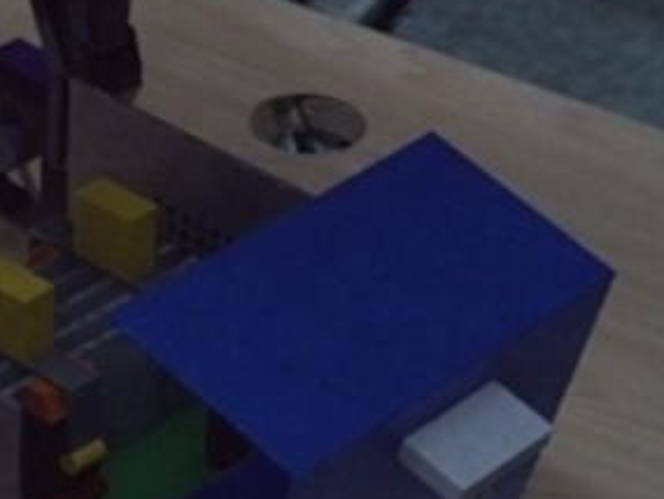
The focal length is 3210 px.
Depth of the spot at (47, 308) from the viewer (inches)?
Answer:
41.0
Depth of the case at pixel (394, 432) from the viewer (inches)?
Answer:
36.9
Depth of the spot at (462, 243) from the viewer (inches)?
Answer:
39.0
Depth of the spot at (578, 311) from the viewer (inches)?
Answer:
39.2
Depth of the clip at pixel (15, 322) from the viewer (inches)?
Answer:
40.8
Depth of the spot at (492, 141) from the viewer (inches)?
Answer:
52.1
